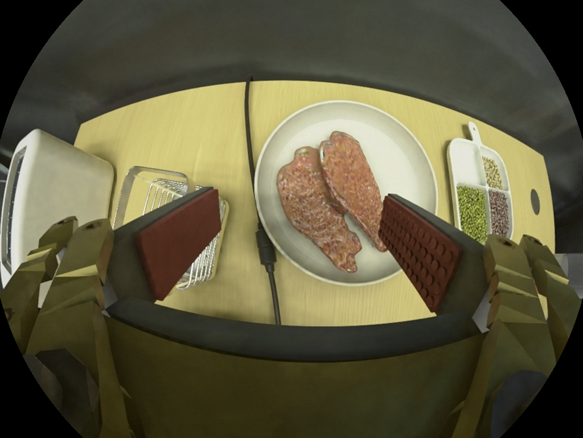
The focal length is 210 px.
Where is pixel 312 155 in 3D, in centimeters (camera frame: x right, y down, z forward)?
(2.3, -7.1, 22.6)

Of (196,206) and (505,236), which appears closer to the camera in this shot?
(196,206)

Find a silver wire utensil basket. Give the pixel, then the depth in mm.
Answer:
(191, 185), 137 mm

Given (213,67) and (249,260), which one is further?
(213,67)

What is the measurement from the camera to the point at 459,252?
4.0cm

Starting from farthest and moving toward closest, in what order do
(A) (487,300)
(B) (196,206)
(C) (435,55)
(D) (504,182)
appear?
(D) (504,182), (C) (435,55), (B) (196,206), (A) (487,300)

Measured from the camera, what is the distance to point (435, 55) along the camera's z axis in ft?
0.666

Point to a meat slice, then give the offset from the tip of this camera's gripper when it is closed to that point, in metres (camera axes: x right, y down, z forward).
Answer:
(356, 194), offset (0.064, -0.020, 0.105)

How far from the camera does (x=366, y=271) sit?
21.3cm

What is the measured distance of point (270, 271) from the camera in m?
0.200

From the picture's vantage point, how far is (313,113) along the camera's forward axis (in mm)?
226

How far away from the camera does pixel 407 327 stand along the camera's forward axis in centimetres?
2.1

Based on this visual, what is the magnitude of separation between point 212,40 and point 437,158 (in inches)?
14.99

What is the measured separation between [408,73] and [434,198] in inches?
9.68

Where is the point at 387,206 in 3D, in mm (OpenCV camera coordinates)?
(43, -6, 86)

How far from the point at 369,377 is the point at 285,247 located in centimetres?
19.6

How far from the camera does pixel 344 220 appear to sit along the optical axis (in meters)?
0.219

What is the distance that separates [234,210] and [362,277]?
0.161 metres

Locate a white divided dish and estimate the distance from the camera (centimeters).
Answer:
(472,165), 23.7 centimeters

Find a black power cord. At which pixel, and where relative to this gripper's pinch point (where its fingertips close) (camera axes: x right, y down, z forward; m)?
[267,255], offset (-0.028, 0.042, 0.093)

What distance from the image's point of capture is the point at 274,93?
254 millimetres
